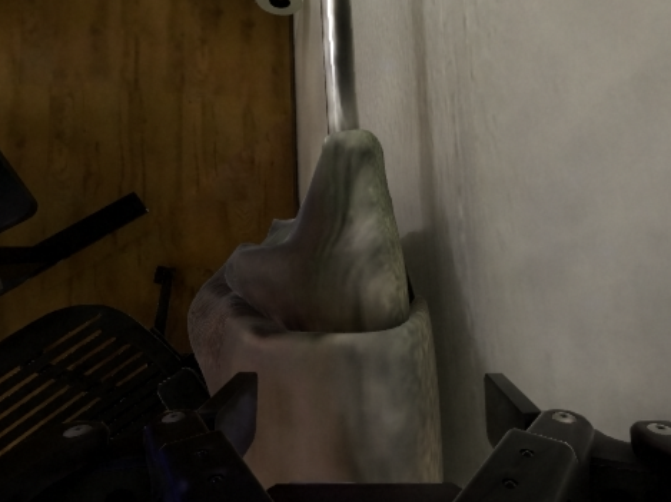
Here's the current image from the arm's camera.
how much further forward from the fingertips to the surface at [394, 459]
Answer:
about 1.1cm
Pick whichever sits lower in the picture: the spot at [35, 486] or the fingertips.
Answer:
the spot at [35, 486]
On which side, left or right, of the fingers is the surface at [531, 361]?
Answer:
right
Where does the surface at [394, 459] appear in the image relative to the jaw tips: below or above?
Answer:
below
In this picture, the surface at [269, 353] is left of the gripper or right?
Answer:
left
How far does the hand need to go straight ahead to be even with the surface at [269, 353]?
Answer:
about 4.1cm
